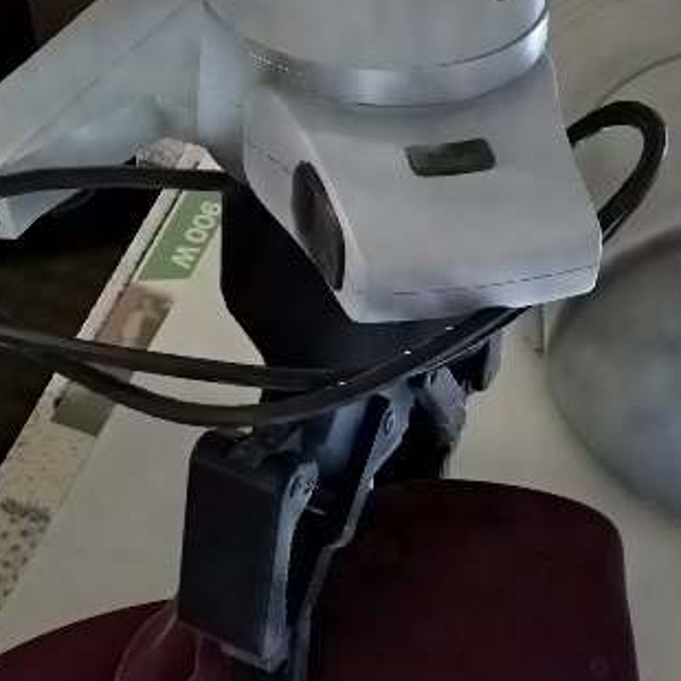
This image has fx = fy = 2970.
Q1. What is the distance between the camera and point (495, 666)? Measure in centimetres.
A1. 85.2

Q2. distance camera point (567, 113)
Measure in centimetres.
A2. 115.9

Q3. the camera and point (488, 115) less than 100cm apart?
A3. yes

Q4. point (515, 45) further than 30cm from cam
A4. yes

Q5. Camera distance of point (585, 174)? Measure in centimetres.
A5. 113.6

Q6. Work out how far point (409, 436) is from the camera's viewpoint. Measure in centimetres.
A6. 88.6

